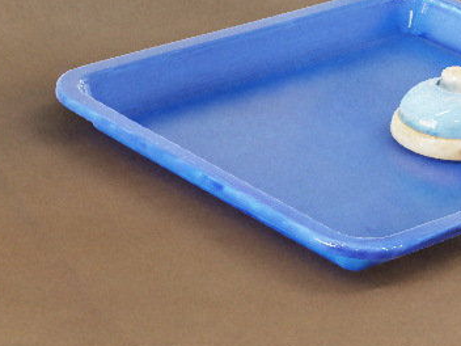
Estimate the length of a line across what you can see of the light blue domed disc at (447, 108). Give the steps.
True span ≈ 5.5 cm
Opposite edges: (447, 68), (447, 159)
Apparent span = 159 - 68 = 91 px
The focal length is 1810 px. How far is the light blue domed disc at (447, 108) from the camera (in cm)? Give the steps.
Distance from the camera = focal length × true span / apparent span = 1810 × 5.5 / 91 = 109.4 cm
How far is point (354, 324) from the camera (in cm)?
89.0
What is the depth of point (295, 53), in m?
1.178
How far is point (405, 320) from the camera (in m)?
0.898
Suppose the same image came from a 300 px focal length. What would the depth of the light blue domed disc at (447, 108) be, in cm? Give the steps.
Distance from the camera = focal length × true span / apparent span = 300 × 5.5 / 91 = 18.1 cm
